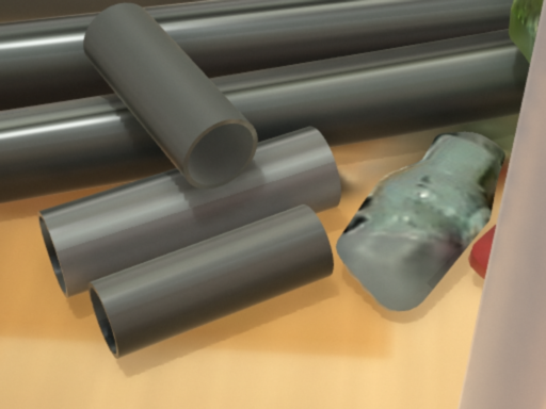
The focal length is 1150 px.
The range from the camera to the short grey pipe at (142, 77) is 15.9 inches.
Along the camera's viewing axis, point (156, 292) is 14.7 inches out.
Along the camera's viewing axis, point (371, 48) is 18.8 inches out.
